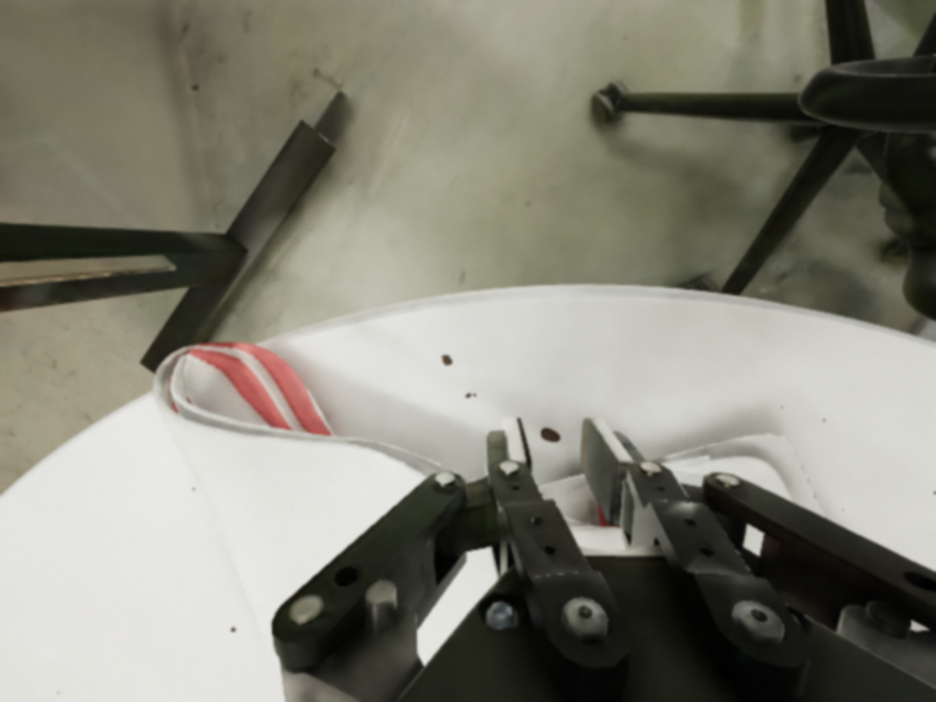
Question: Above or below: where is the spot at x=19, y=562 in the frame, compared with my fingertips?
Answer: below

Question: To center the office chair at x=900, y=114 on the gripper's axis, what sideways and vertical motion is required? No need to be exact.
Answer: right 30 centimeters and up 17 centimeters

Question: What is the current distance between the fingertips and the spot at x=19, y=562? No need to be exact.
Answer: 28 centimeters

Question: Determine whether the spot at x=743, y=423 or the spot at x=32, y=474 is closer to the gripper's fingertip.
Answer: the spot at x=743, y=423

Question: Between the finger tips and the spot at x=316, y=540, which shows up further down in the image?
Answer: the spot at x=316, y=540

